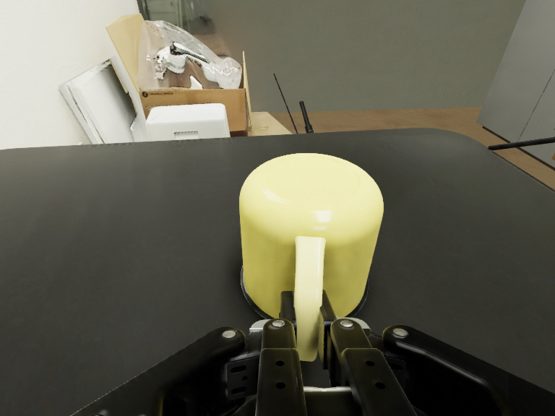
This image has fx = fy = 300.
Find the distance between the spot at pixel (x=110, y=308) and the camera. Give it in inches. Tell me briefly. It's about 8.1 in away.
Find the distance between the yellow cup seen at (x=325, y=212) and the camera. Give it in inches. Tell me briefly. It's about 6.0 in away.
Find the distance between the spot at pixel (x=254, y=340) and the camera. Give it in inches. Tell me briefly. It's about 4.6 in away.
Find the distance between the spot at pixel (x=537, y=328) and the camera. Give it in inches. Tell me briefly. It's about 7.7 in away.
